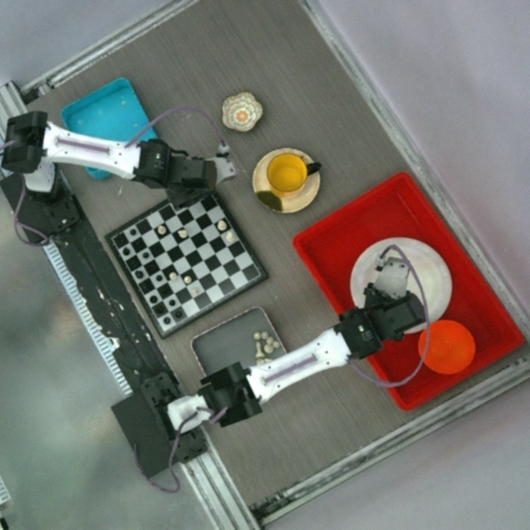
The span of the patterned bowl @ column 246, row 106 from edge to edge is 0.10 m.
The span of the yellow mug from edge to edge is 0.09 m.
